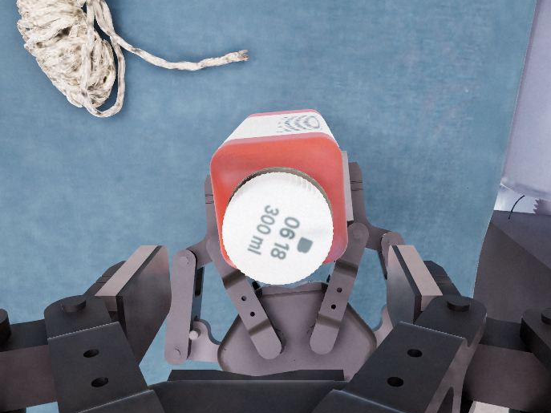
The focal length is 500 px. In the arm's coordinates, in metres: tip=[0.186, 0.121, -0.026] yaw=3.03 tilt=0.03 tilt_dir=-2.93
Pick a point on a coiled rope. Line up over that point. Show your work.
Coiled rope: at (48, 21)
Going straight down, the gripper lands at: (280, 243)
Gap right in the image: about -0.157 m
Gap up in the image: about 0.090 m
Image right, in the arm's axes = (cos(yaw), sin(yaw)) = (cos(3.03), sin(3.03)) = (-0.994, 0.111)
Image up, in the arm's axes = (-sin(yaw), cos(yaw)) = (-0.111, -0.994)
Move = gap right * image right + gap up * image up = -0.157 * (-0.994, 0.111) + 0.090 * (-0.111, -0.994) = (0.146, -0.107) m
Goal = tip + move = (0.186, 0.121) + (0.146, -0.107) = (0.332, 0.014) m
Length of the move = sqrt(0.146^2 + (-0.107)^2) = 0.181 m
Already lined up (within 0.02 m)? 0.181 >= 0.02, so no
